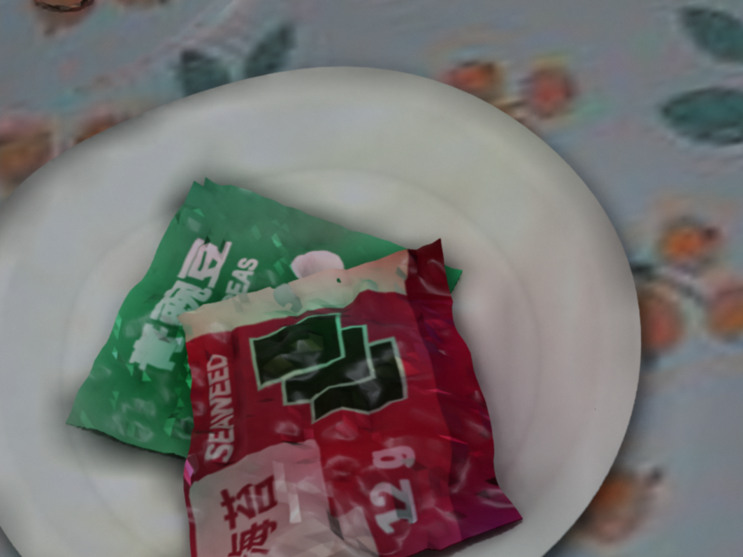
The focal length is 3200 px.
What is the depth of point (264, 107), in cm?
102.4
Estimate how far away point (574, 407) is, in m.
0.952
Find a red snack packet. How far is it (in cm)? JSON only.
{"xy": [280, 393], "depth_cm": 95.9}
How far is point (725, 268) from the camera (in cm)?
98.0
